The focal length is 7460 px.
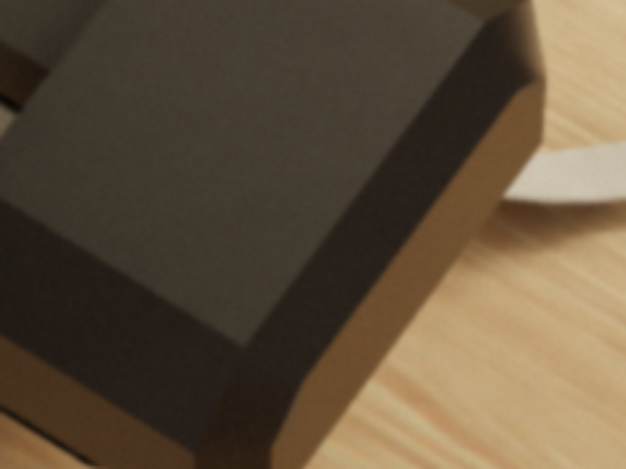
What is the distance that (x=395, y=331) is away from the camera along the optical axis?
0.767m

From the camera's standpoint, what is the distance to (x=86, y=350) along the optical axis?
74.6 cm

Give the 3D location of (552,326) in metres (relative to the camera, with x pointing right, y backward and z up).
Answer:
(0.028, -0.883, -0.011)

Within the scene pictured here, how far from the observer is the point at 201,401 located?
29.23 inches

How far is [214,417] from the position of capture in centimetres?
74.2

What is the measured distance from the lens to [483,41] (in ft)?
2.476

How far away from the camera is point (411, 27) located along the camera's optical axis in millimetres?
754

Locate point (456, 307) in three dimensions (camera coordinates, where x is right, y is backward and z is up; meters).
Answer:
(0.017, -0.884, -0.009)

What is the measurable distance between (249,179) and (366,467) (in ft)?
0.433

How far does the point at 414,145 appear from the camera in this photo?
2.461 feet

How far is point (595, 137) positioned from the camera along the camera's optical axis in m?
0.894

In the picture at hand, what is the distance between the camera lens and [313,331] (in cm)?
74.4

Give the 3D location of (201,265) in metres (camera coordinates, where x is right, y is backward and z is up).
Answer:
(-0.011, -0.743, -0.003)
